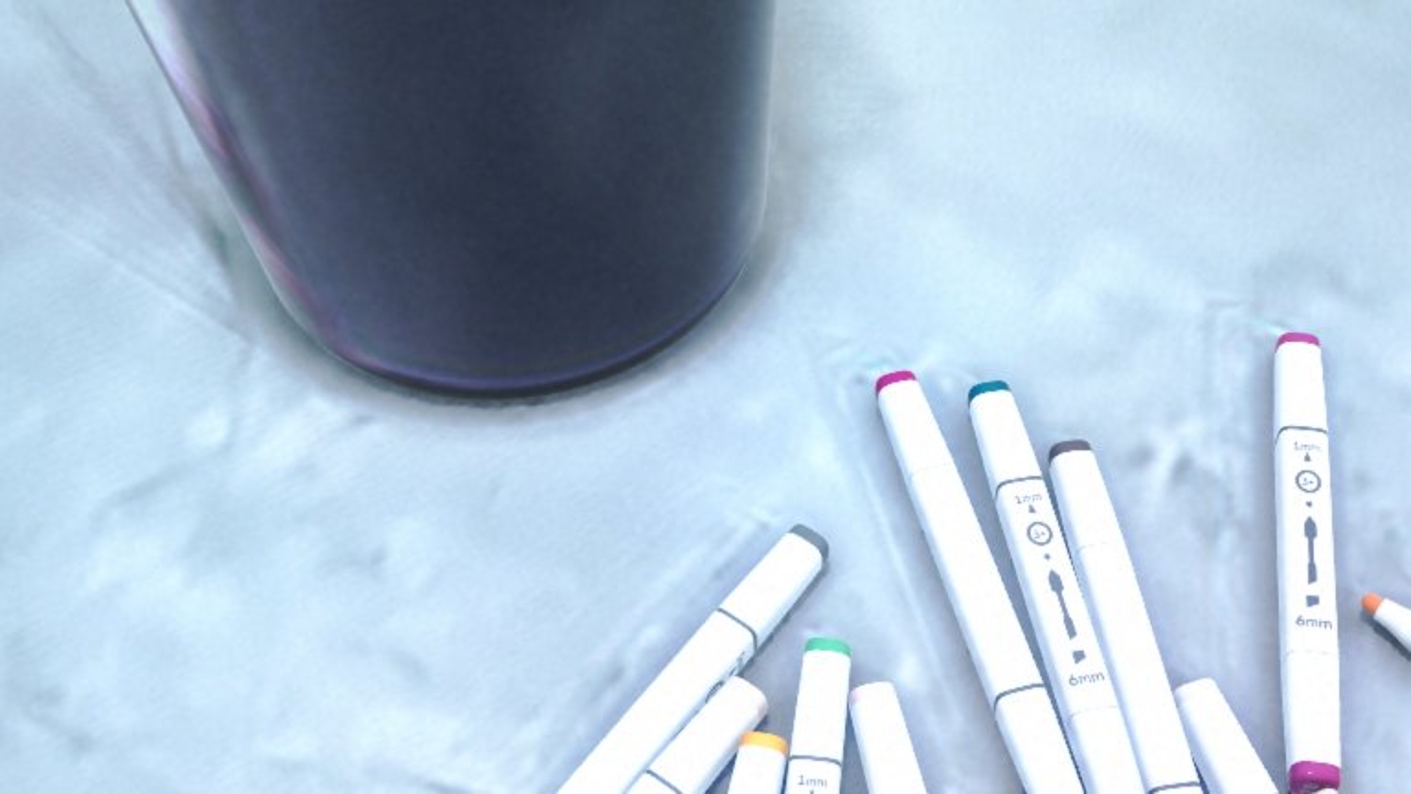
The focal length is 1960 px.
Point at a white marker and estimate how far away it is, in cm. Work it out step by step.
Position in the image: (1020, 690)
Endpoints: (950, 597), (1001, 577)
Apparent size = sqrt((1001 - 950)^2 + (597 - 577)^2) = 55 px
True size ≈ 1.6 cm
Depth = focal length * true size / apparent size = 1960 * 1.6 / 55 = 57.0 cm
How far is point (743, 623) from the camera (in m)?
0.551
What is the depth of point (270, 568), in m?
0.584
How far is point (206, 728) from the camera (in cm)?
55.3
